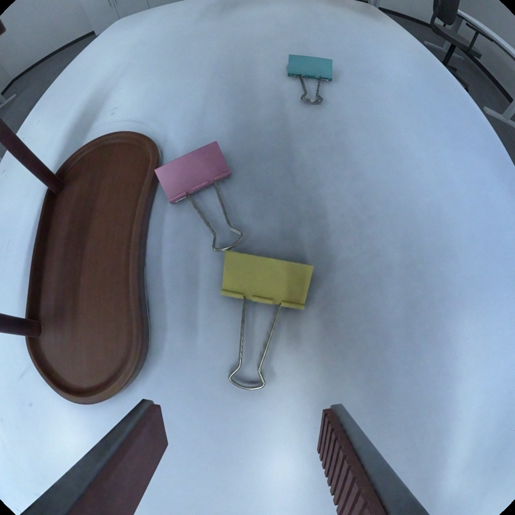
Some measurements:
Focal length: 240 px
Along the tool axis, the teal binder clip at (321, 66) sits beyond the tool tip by 5 inches.
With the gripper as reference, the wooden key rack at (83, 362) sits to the left.
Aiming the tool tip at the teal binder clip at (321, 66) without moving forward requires 3 inches to the right and 11 inches up.
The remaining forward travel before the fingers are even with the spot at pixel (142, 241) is 3 inches.
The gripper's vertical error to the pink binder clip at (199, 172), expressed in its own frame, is 5 inches up.
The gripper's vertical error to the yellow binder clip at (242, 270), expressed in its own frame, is 2 inches up.
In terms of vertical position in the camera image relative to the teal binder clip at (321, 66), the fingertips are further down.
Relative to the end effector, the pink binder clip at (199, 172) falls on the left.
